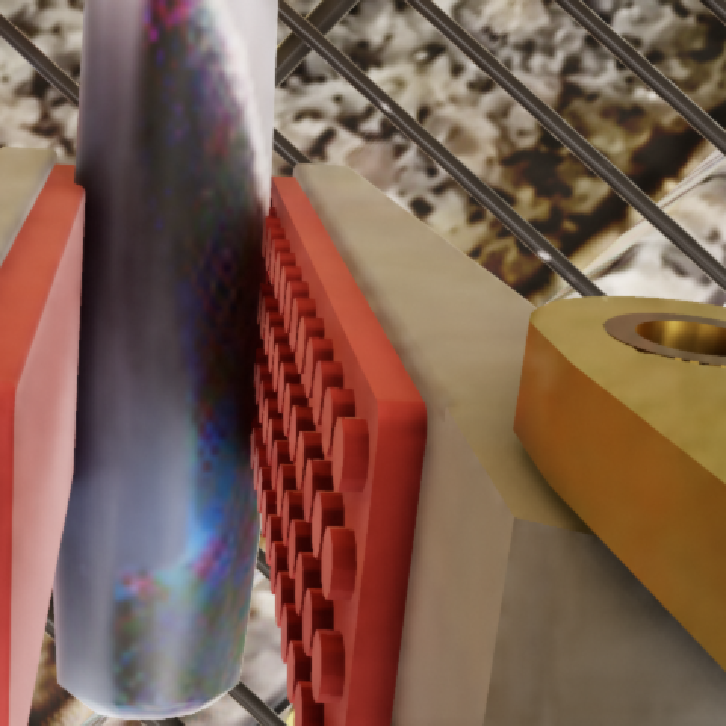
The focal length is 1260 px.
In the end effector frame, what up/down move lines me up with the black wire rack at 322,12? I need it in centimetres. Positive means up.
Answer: 1.6
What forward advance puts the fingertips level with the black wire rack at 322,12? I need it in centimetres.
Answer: 15.8
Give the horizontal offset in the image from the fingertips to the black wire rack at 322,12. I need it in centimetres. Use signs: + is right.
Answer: 3.1
